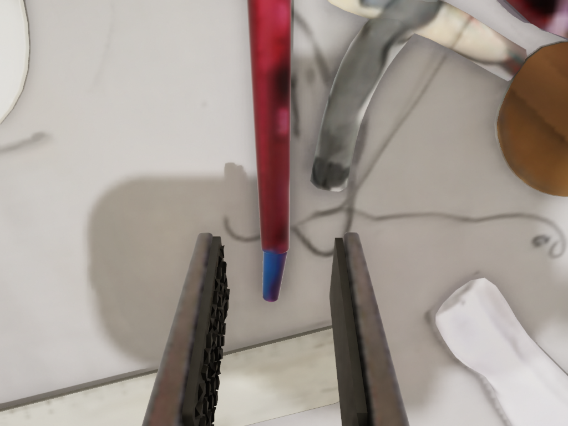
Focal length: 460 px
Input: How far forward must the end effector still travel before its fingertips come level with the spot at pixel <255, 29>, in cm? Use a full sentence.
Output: In the gripper's forward direction, the gap from the tips to the spot at pixel <255, 29> measures 4.6 cm.
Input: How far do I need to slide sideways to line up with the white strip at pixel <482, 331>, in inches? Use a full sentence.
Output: Taken left-right from the claw, the white strip at pixel <482, 331> is located 2.9 in right.
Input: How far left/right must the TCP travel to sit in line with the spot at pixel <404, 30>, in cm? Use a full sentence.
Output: The lateral shift required before the jaws line up with the spot at pixel <404, 30> is 4.0 cm right.
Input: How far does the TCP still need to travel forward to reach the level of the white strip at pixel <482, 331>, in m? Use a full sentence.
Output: To be level with the white strip at pixel <482, 331>, the gripper must still advance 0.011 m.
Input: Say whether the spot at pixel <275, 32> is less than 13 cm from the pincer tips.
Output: Yes.
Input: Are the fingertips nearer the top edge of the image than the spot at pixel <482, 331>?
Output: Yes.
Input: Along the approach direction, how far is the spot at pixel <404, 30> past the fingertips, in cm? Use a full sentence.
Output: Measured along the approach axis, the fingertips are short of the spot at pixel <404, 30> by 5.8 cm.
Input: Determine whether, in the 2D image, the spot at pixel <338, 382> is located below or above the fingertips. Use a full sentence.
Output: The spot at pixel <338, 382> appears below the fingertips in the 2D image.
